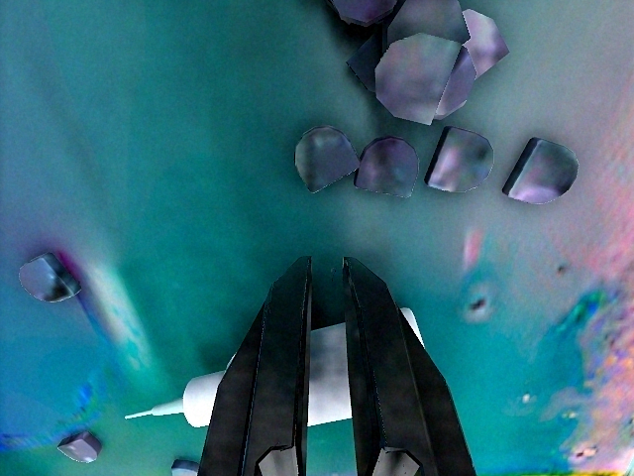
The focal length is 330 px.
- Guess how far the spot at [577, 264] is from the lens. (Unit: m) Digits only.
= 0.117
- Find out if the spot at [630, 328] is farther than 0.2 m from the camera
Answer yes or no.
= no
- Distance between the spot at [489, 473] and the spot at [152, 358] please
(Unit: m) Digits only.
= 0.182
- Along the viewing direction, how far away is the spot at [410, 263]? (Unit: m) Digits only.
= 0.120
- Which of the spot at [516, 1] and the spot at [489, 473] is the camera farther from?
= spot at [489, 473]
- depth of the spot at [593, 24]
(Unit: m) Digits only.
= 0.086
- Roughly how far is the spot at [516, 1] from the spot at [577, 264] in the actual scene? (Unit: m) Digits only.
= 0.088
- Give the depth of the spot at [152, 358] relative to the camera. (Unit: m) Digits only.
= 0.147
